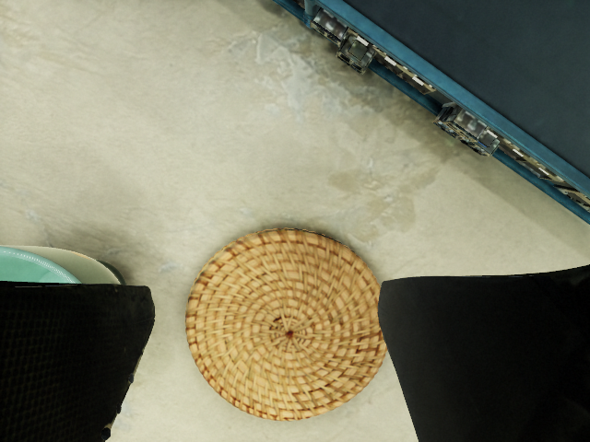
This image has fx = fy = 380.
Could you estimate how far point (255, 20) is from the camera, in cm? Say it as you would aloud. eighteen centimetres
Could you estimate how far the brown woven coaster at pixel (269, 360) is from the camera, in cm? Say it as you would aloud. twenty centimetres
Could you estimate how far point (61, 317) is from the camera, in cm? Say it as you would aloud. seven centimetres
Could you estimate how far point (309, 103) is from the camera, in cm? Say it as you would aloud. eighteen centimetres
